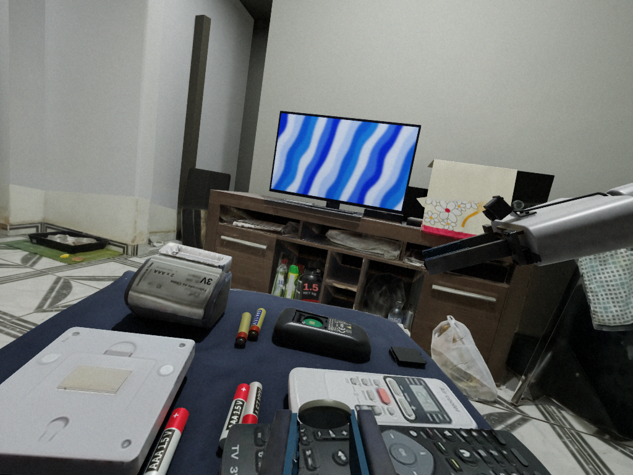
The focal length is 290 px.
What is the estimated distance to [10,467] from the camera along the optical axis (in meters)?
0.126

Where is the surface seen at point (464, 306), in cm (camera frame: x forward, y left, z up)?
(131.7, -67.6, -31.5)

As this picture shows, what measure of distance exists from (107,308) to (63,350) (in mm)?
97

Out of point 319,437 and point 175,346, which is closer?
point 319,437

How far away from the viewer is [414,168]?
1760mm

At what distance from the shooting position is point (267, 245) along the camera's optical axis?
1539mm

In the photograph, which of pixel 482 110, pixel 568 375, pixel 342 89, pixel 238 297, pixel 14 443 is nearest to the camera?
pixel 14 443

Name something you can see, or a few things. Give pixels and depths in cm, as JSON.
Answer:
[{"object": "black glucose meter", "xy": [321, 332], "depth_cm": 27.2}, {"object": "coin battery", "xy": [325, 419], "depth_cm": 10.5}, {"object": "television", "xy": [363, 176], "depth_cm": 146.1}]

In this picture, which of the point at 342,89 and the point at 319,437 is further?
the point at 342,89

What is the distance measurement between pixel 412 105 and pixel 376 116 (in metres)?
0.211

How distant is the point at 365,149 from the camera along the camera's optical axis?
1.443 metres

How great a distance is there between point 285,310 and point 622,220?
32.7 cm

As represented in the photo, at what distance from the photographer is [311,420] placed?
4.17 inches

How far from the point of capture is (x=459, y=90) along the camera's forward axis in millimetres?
1653

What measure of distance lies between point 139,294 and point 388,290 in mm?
1385

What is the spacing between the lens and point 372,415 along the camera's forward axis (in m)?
0.105

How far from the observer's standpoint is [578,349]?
1.136m

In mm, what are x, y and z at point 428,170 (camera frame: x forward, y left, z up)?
(1742, -673, 405)
